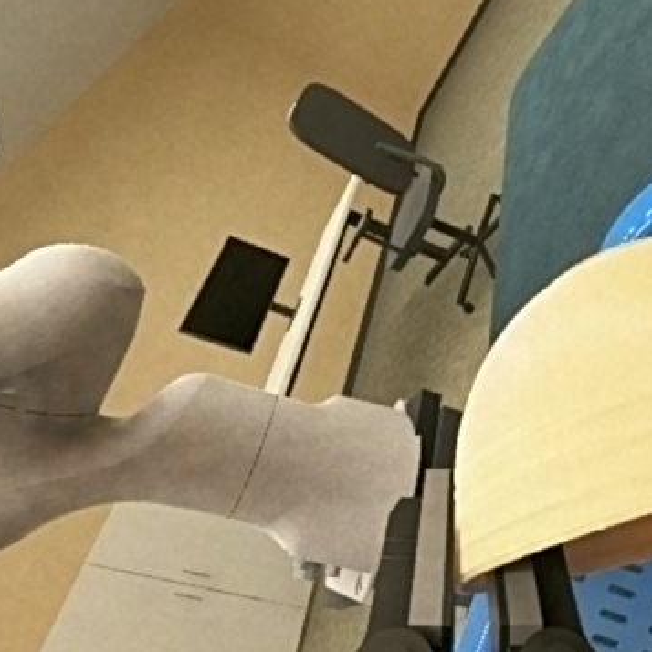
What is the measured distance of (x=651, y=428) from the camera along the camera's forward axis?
0.072 meters

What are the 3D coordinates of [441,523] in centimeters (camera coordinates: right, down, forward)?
(2.4, 3.6, 11.0)

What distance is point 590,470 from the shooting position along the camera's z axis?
77mm

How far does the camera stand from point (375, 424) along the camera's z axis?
570 millimetres

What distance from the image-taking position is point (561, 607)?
95 millimetres

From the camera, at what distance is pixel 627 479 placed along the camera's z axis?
72mm

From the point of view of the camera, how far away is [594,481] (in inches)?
2.98

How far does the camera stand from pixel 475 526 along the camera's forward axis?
9.8 centimetres

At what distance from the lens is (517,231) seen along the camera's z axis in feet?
1.691

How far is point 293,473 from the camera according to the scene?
0.529 meters

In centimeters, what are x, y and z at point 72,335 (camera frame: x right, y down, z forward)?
(-18.3, -0.3, 50.1)
